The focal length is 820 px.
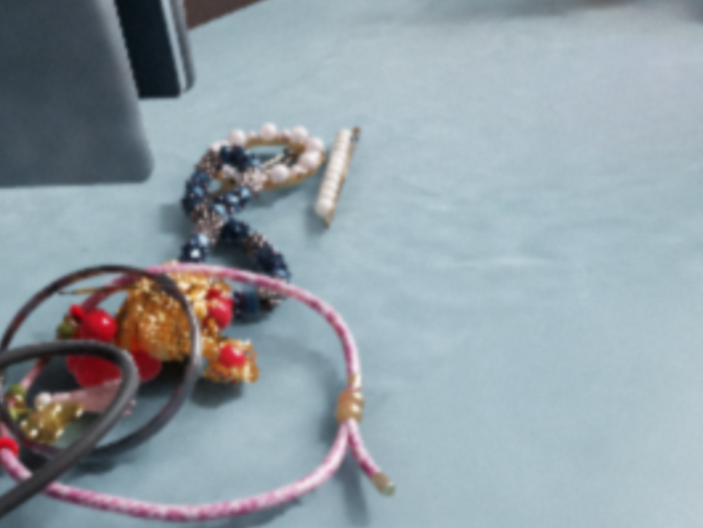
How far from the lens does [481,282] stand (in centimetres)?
20.8

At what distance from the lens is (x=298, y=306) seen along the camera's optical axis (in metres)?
0.203

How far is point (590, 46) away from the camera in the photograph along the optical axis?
0.354 meters

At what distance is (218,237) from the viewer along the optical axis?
23.0 centimetres

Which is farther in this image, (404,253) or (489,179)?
(489,179)

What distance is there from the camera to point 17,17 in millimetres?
86

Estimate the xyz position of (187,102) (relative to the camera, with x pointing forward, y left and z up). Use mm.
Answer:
(328, 67, 66)

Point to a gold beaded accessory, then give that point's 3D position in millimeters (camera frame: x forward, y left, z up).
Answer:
(171, 335), at (174, 39, -15)

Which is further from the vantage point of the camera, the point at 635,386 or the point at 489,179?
the point at 489,179

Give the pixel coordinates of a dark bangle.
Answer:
[115, 447]

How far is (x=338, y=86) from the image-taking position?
33.2 cm

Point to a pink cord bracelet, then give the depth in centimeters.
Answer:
(348, 399), 16.5 centimeters

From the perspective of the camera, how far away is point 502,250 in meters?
0.220

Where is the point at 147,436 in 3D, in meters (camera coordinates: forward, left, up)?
(0.159, 0.041, -0.034)

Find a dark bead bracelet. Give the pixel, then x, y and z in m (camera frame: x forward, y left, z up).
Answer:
(255, 245), at (0.217, 0.026, 0.005)

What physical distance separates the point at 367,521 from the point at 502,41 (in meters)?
0.271

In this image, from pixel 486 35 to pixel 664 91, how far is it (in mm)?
95

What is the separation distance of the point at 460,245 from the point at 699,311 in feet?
0.196

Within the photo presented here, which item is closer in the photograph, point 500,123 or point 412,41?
point 500,123

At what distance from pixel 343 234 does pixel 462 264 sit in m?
0.036

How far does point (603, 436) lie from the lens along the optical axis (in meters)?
0.162
